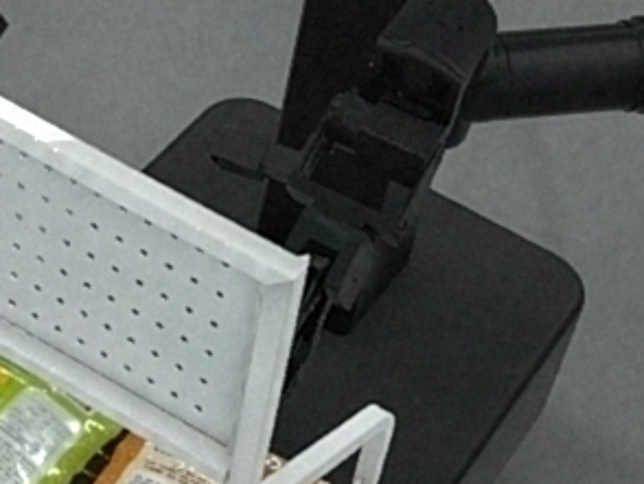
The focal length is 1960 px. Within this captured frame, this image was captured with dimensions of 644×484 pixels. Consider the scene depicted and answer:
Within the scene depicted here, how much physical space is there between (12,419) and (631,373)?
5.099 feet

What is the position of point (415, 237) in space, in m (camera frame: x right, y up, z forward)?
(0.117, 0.006, 2.473)

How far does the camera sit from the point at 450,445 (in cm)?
231.1

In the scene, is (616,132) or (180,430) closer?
(180,430)

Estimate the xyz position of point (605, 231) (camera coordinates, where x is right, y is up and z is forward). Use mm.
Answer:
(441, 17, 3058)

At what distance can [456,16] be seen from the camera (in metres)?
1.57

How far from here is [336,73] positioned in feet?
7.05

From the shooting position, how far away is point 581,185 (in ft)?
10.24

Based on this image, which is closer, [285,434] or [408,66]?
[408,66]

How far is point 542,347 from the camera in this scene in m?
2.45

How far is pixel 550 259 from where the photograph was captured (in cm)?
255.8

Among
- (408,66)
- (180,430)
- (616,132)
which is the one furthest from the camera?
(616,132)

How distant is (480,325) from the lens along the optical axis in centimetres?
245.5

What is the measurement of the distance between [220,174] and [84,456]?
43.71 inches

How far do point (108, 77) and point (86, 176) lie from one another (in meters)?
2.14

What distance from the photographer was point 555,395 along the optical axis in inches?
110.47

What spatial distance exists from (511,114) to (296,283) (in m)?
0.68
